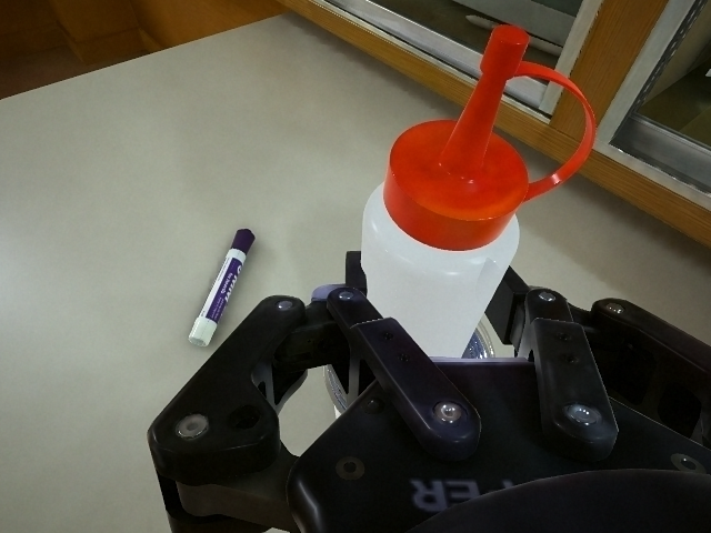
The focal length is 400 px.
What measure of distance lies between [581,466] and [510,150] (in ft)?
0.285

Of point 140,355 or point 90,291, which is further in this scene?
point 90,291

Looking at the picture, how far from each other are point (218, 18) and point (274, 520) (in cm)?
167.3

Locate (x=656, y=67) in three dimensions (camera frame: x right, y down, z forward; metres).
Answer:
(0.210, -0.140, 0.280)

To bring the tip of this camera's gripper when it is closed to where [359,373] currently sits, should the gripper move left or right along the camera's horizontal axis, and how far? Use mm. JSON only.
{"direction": "left", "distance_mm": 26}

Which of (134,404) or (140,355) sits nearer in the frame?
(134,404)

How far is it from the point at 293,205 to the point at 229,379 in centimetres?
35.7

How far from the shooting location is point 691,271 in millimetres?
389

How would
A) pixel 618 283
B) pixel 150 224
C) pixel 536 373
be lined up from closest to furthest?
pixel 536 373
pixel 618 283
pixel 150 224

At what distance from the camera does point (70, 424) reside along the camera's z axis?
0.960 ft

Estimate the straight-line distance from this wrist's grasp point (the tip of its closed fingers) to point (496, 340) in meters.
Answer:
0.199

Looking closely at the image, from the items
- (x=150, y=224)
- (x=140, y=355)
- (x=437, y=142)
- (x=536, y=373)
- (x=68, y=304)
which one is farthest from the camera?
(x=150, y=224)

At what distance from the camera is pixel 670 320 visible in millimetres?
355

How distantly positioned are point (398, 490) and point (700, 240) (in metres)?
0.357

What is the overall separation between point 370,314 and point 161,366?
0.269 meters

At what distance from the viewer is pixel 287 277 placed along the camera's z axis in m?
0.376

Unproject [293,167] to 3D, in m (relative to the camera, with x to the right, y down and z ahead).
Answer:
(-0.072, -0.117, 0.471)

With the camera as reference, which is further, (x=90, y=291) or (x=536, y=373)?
(x=90, y=291)

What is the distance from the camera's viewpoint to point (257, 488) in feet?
0.247

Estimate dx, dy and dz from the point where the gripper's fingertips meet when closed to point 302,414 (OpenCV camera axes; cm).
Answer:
(-6.7, 11.0, 12.5)

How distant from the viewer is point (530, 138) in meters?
0.376

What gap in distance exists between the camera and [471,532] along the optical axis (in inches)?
1.61

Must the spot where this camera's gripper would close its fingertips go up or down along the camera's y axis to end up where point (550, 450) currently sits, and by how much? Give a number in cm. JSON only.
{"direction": "down", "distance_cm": 3.4}

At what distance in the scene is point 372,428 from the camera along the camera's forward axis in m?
0.081

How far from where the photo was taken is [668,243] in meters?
0.410

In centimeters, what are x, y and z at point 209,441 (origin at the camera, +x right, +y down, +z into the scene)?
(-2.7, 3.2, 7.3)
